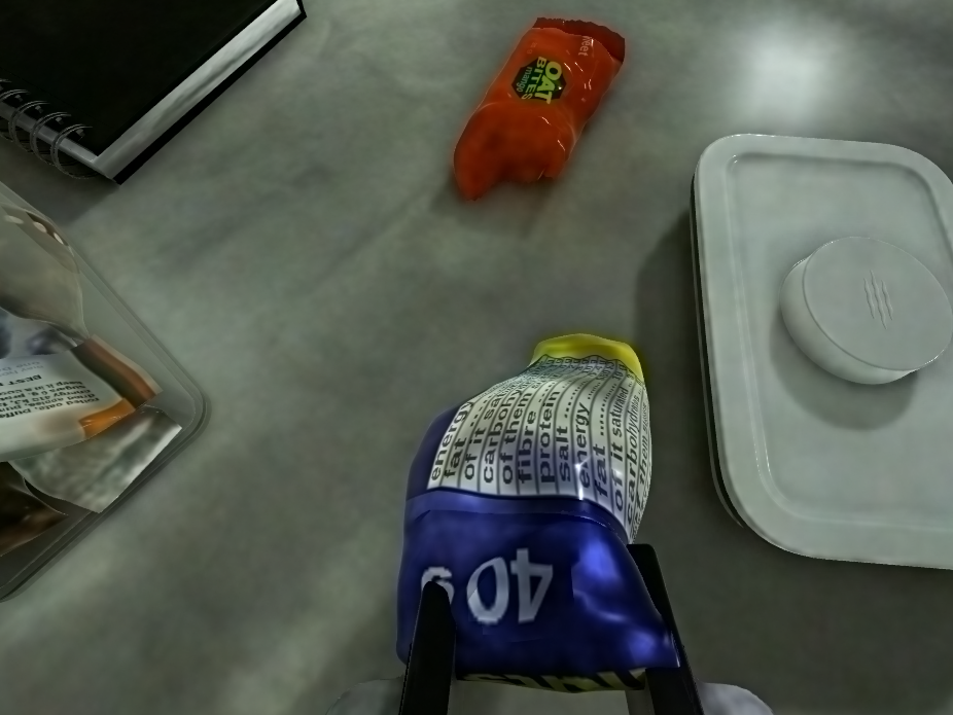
(1) I'd like to know which is nearer the camera: the orange packet at (545, 71) or the blue packet at (517, 526).
Solution: blue packet
(2) Grasp planning: width of the orange packet at (545, 71) in inches? Digits only.
Solution: 1.8
